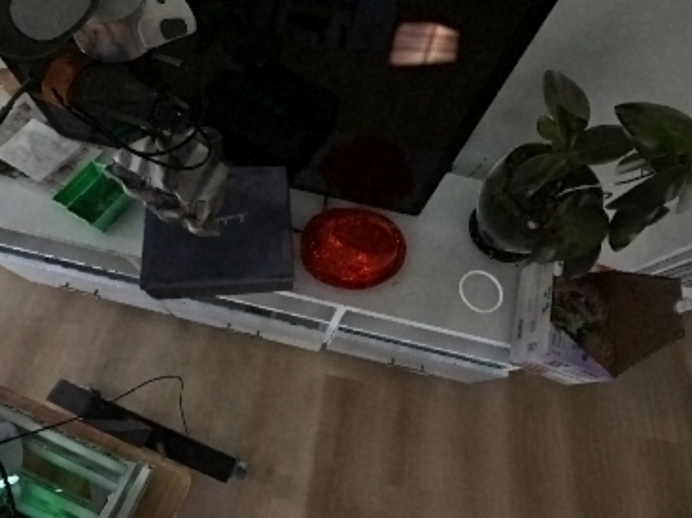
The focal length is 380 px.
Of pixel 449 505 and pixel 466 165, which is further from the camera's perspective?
pixel 449 505

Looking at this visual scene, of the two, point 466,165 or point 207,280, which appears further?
point 466,165

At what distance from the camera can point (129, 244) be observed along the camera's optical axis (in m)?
0.863

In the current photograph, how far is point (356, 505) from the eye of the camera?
4.184 feet

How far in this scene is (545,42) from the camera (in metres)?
0.780

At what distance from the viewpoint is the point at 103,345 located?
1320mm

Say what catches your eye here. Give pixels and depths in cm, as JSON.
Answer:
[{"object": "red hat", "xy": [326, 250], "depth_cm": 86.5}, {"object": "white ring", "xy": [475, 293], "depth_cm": 95.5}, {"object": "potted plant", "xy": [530, 208], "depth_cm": 81.7}, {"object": "white paper", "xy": [31, 155], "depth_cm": 87.2}, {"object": "open cardboard box", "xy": [634, 309], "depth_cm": 79.4}]

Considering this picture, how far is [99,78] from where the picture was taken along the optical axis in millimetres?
374

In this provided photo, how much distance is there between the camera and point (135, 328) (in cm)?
135.9

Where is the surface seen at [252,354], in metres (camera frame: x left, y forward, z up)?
(0.362, 1.393, -0.348)

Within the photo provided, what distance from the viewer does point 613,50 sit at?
780 mm

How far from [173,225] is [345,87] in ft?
1.453

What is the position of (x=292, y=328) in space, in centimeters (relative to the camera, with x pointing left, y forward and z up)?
(16.7, 108.6, -19.3)

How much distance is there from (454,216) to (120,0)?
34.13 inches

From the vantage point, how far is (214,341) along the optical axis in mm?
1388

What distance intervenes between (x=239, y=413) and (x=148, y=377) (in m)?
0.349

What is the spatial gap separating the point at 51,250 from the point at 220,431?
2.577ft

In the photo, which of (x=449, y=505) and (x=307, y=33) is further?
(x=449, y=505)
